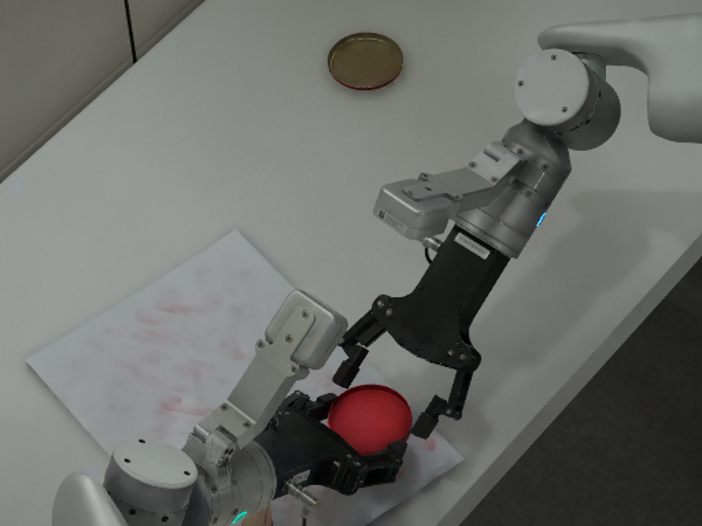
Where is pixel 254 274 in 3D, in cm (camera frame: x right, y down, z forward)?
(-7.9, 1.0, 216.9)

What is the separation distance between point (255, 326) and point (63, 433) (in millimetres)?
179

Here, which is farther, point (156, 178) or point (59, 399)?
point (156, 178)

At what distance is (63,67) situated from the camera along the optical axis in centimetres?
225.6

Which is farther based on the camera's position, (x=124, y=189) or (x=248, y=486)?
(x=124, y=189)

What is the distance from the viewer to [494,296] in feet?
7.05

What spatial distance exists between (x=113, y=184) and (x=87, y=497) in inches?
22.13

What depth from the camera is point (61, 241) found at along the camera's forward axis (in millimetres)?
2203

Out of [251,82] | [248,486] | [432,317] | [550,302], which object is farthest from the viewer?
[251,82]

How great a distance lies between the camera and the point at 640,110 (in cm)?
227.1

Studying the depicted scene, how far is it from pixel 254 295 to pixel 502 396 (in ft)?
0.73

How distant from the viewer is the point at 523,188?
6.422 ft

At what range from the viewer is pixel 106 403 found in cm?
209.4

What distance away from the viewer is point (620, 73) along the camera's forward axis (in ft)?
7.54

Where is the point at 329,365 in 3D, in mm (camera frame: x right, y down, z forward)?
(-17, 81, 2110)

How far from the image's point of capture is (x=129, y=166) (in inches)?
88.68

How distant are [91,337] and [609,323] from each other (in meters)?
0.42

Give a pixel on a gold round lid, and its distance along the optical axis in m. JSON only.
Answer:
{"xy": [366, 70], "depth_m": 2.311}
